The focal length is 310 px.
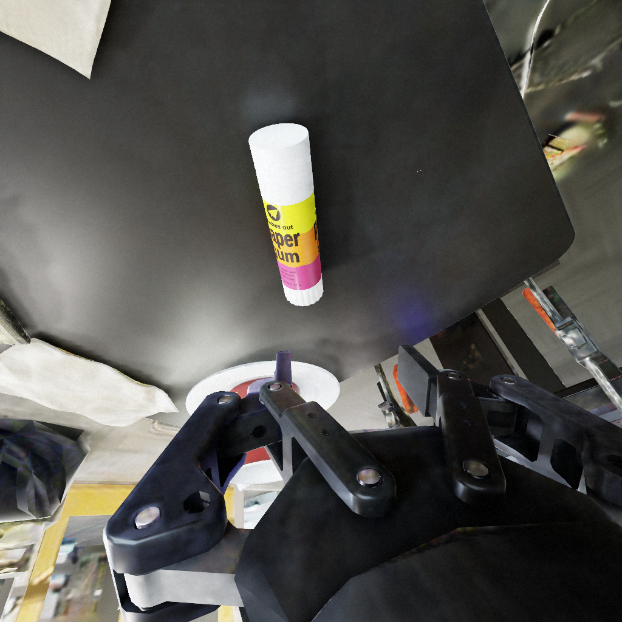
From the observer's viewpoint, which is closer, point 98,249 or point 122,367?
point 98,249

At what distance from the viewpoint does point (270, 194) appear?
16.3 centimetres

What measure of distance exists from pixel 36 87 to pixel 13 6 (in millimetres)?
32

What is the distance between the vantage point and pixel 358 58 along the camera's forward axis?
146 millimetres

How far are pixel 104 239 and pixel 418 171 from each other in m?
0.208

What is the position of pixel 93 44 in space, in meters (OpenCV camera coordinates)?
(-0.088, -0.107, 0.123)

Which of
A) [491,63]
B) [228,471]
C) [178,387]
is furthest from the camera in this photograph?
[178,387]

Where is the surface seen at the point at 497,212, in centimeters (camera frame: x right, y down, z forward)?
(14.0, -7.4, 23.1)

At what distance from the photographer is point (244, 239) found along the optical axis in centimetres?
21.5

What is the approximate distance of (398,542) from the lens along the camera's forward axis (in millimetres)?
62

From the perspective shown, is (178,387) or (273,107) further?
(178,387)

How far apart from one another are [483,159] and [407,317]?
16.2 cm

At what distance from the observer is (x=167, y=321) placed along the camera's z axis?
267 millimetres

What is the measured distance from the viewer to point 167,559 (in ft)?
0.208

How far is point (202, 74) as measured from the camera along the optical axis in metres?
0.142

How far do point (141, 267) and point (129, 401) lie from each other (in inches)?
8.44

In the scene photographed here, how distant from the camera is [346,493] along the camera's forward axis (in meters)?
0.068

